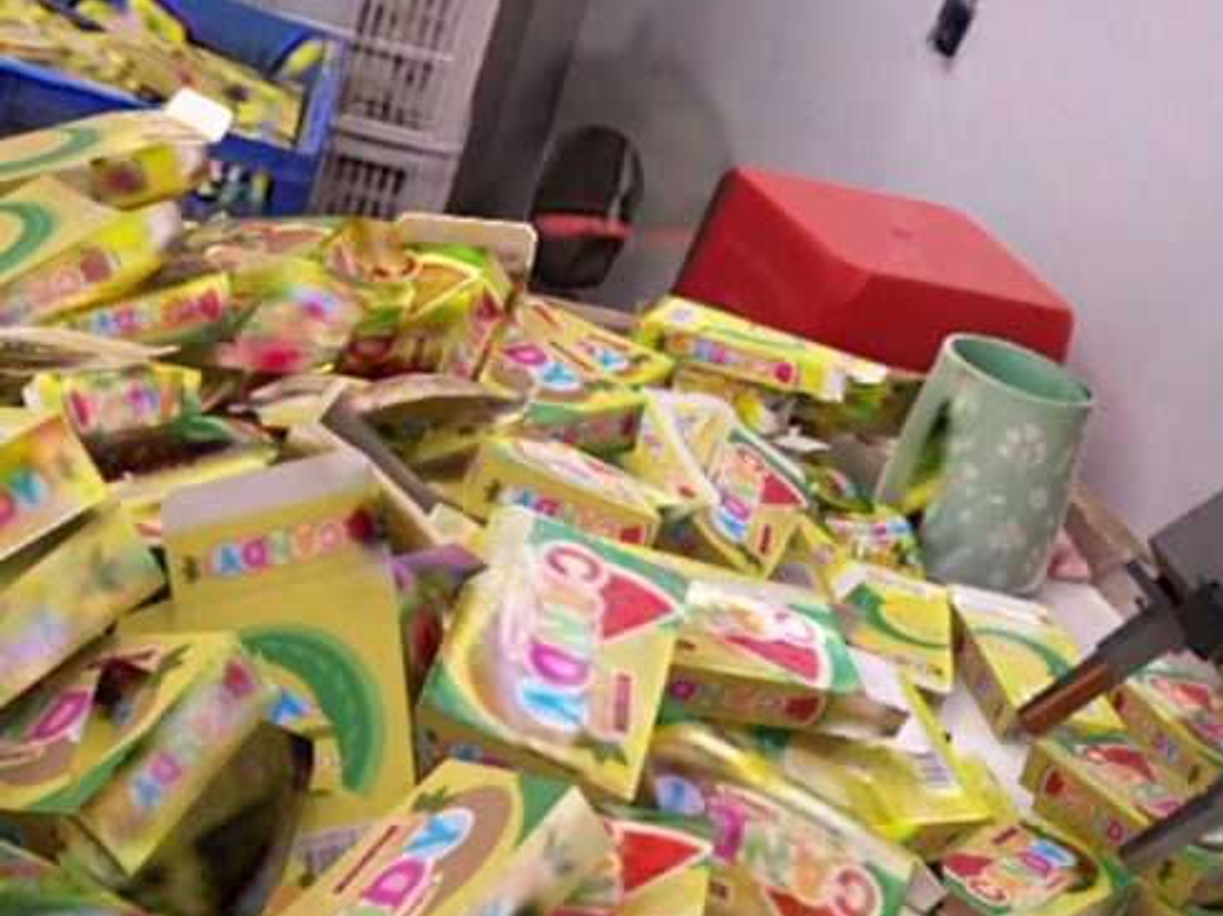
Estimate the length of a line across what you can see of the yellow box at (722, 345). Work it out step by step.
Actual span: about 10.7 cm
Endpoints: (639, 319), (845, 385)
Span in the image = sqrt((845 - 639)^2 + (385 - 319)^2) = 216 px
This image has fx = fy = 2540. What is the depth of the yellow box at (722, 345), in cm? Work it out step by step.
Depth = focal length * actual span / span in the image = 2540 * 10.7 / 216 = 125.8 cm
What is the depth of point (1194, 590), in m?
0.96
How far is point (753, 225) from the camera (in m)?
2.30
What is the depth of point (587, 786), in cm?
60.6
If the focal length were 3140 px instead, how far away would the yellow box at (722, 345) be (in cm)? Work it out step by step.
Depth = focal length * actual span / span in the image = 3140 * 10.7 / 216 = 155.5 cm
